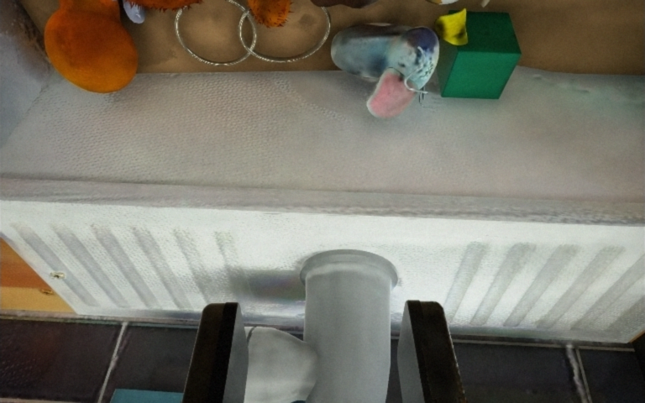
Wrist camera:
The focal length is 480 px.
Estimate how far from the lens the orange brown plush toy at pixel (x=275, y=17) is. 186 mm
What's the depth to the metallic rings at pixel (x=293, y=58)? 246 mm
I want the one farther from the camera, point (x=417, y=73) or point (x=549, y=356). point (x=549, y=356)
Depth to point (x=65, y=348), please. 280 mm
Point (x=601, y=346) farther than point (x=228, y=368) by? 189 mm
